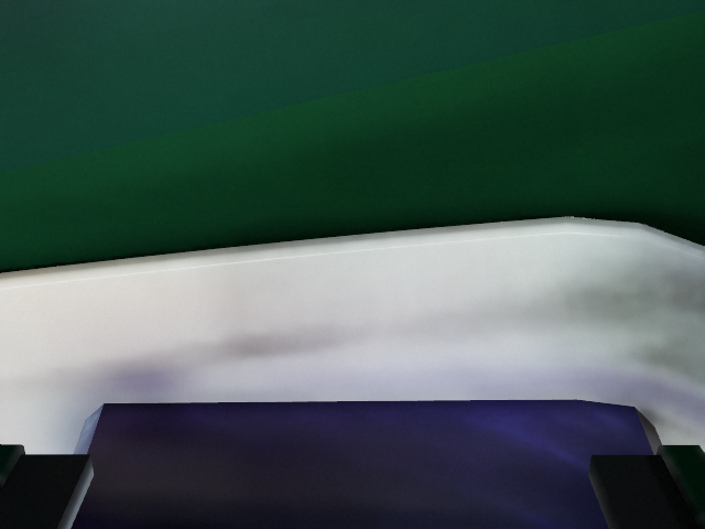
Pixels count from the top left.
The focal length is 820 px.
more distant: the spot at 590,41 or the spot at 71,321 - The spot at 71,321
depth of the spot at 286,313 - 130 millimeters
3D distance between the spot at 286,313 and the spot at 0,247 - 46 millimeters
